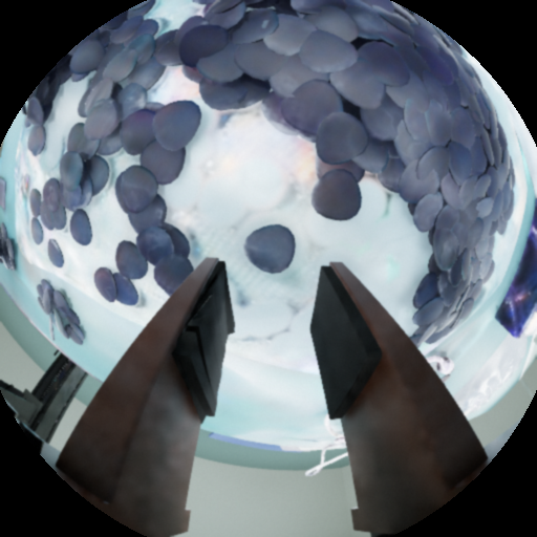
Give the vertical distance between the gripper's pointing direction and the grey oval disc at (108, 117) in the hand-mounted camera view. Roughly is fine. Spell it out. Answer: Seven centimetres up
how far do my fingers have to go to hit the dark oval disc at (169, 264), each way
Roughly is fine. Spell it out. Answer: Four centimetres left / one centimetre up / one centimetre forward
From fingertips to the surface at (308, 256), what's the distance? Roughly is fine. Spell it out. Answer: Three centimetres
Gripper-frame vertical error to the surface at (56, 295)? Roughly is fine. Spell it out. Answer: Two centimetres down
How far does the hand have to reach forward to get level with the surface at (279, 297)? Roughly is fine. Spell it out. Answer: Two centimetres
